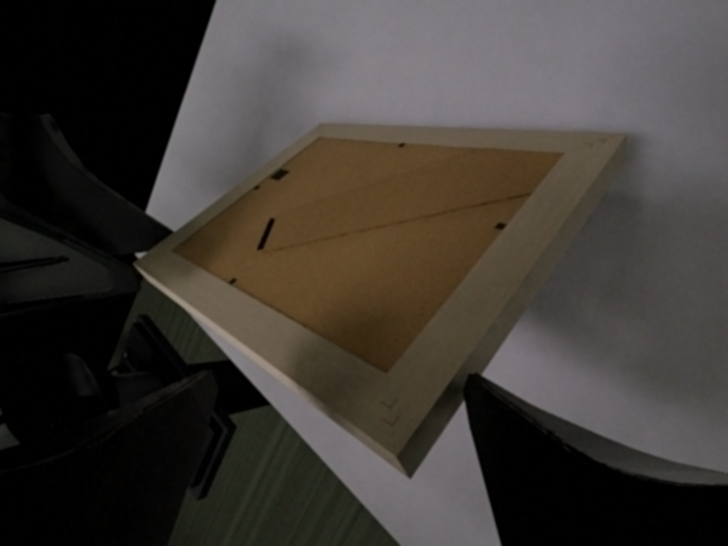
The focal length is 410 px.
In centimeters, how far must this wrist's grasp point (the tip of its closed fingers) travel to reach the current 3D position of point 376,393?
1.8

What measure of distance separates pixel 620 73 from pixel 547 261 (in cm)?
15.7

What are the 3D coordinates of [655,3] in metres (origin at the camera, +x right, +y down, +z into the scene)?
(0.170, -0.158, 0.242)

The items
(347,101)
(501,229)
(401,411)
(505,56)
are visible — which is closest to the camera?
(401,411)

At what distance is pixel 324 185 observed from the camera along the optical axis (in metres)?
0.282

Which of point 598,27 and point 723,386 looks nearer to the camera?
point 723,386

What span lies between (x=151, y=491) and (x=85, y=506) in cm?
2.6

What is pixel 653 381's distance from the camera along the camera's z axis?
23.0cm

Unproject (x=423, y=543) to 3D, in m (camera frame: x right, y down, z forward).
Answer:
(0.043, 0.197, 0.301)

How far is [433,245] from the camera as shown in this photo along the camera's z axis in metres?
0.198

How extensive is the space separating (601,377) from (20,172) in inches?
14.99

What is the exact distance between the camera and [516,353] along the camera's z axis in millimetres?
273

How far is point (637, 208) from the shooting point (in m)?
0.240

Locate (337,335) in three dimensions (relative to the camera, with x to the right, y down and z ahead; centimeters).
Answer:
(-1.1, 2.6, 17.6)

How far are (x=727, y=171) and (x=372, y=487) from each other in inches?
12.28

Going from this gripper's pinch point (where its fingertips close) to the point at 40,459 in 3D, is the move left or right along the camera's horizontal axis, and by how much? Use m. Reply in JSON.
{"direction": "left", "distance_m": 0.046}

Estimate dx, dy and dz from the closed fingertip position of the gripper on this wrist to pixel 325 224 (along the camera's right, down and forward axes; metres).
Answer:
(-0.014, -0.061, 0.102)

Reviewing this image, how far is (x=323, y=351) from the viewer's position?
170 mm

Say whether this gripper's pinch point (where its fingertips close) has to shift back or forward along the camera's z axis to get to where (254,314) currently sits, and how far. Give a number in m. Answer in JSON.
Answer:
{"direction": "forward", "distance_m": 0.063}

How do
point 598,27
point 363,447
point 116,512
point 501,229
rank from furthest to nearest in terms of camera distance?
1. point 363,447
2. point 598,27
3. point 501,229
4. point 116,512

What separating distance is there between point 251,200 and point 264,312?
130 millimetres

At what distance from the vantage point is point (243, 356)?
43.1 cm

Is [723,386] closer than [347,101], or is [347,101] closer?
[723,386]

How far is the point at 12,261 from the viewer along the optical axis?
205 millimetres

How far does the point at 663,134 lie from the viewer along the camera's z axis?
0.235 metres

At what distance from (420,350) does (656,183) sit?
0.605ft
